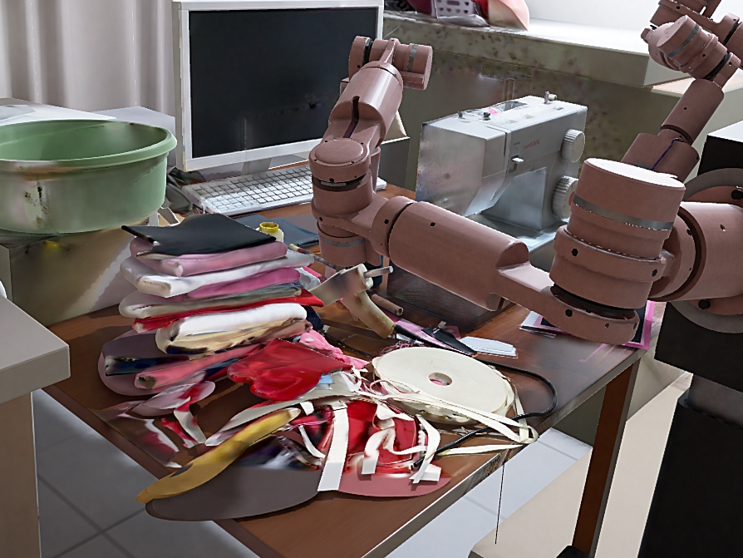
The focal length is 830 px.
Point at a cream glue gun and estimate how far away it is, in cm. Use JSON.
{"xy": [328, 293], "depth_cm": 122.0}
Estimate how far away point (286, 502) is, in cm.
84.4
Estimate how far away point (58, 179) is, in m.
1.09
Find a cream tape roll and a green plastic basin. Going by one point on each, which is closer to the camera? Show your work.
Cream tape roll: pixel (478, 385), depth ≈ 108.1 cm
Green plastic basin: pixel (87, 155), depth ≈ 134.5 cm
Depths: 108.1 < 134.5
Closer to the camera: cream tape roll
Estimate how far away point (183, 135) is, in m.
1.59
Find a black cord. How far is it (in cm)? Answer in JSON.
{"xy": [551, 387], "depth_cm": 110.4}
